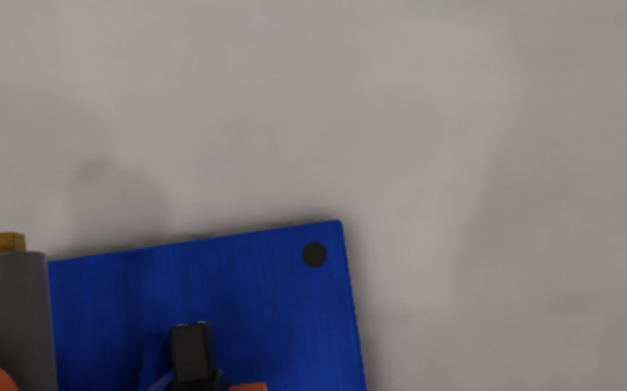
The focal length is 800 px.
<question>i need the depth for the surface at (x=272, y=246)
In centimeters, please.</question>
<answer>The camera is 25.1 centimeters from the surface at (x=272, y=246).</answer>
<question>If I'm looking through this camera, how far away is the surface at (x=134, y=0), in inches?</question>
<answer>I'd estimate 10.7 inches.</answer>
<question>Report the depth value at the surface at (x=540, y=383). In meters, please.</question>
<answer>Approximately 0.251 meters.</answer>
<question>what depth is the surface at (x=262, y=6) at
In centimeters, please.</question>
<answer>27.0 centimeters from the camera.</answer>
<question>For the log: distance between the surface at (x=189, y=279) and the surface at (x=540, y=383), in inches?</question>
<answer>About 4.5 inches apart.</answer>
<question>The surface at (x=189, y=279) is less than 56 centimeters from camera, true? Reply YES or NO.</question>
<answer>YES.</answer>
